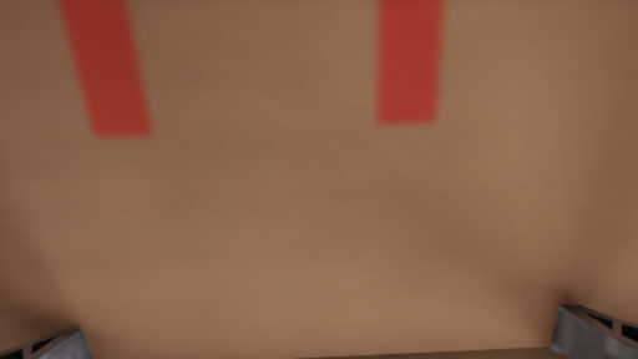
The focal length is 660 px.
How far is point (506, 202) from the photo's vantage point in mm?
101

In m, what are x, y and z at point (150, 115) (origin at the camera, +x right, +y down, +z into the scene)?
(-0.024, -0.009, 0.092)

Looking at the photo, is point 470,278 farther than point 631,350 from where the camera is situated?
Yes

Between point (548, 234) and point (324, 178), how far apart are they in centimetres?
3.8

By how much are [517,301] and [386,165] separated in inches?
1.45

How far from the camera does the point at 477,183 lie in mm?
99

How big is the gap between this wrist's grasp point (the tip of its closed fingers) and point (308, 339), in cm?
0.8

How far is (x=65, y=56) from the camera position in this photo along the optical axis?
8.7cm

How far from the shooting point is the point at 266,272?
108 millimetres

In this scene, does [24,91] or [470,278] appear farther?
[470,278]

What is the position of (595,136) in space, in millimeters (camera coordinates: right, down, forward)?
(40, -6, 95)

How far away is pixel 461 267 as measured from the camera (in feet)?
0.356

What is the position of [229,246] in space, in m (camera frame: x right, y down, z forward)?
(-0.014, 0.011, 0.105)

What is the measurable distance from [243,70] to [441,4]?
2.7 cm

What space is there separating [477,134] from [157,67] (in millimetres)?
46

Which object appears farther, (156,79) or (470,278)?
(470,278)

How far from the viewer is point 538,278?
0.110 metres

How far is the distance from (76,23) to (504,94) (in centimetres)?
5.8

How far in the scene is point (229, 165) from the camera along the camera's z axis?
0.317 feet

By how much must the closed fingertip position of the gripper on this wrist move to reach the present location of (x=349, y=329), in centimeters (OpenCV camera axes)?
(0.5, -0.6, -0.8)

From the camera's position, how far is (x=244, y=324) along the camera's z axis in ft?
0.375

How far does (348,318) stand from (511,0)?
0.059 m

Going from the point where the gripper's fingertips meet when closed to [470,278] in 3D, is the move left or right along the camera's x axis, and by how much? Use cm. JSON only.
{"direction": "right", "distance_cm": 2.4}

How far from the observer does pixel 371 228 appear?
0.104 m
